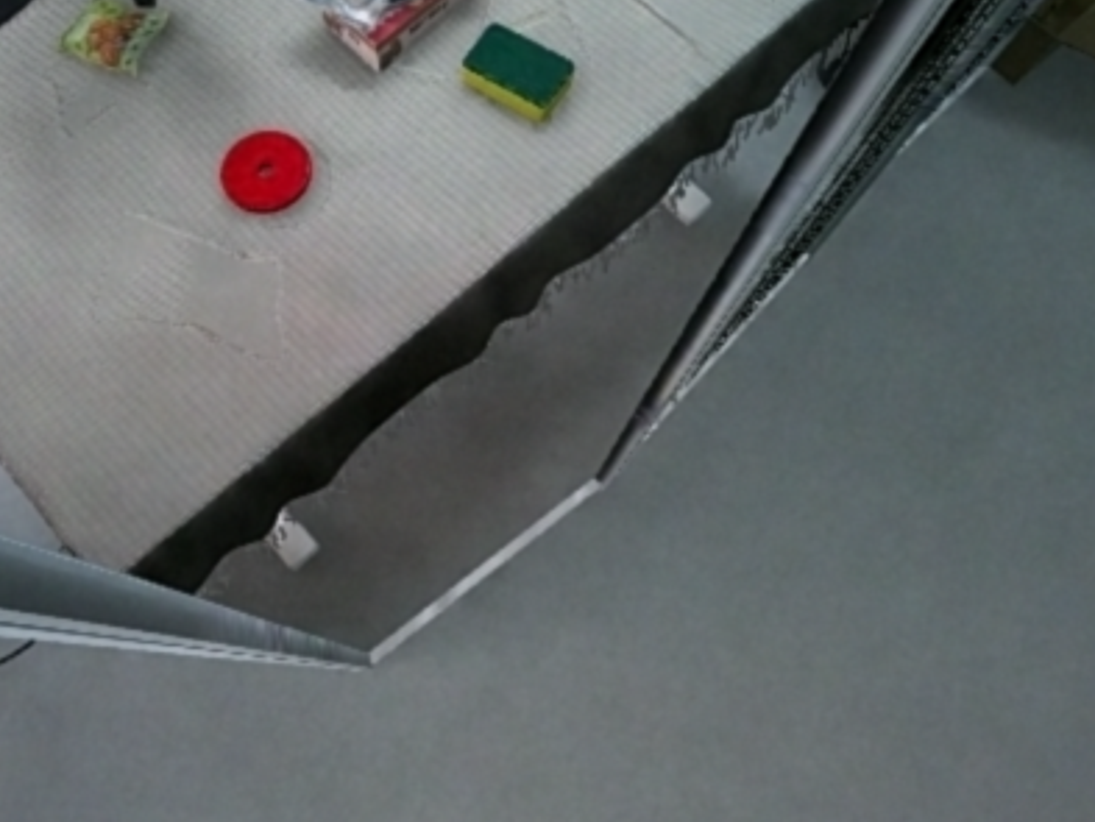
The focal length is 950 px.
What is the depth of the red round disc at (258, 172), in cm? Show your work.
True size: about 9.8 cm
Endpoints: (220, 172), (312, 172)
Size in the image = 312 - 220 = 92 px
Depth = focal length * true size / size in the image = 950 * 9.8 / 92 = 101.2 cm
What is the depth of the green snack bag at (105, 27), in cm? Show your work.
True size: about 9.1 cm
Endpoints: (78, 18), (150, 43)
Size in the image = sqrt((150 - 78)^2 + (43 - 18)^2) = 76 px
Depth = focal length * true size / size in the image = 950 * 9.1 / 76 = 113.8 cm
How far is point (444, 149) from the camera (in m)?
1.012
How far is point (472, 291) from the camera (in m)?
0.968
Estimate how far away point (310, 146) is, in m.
1.022
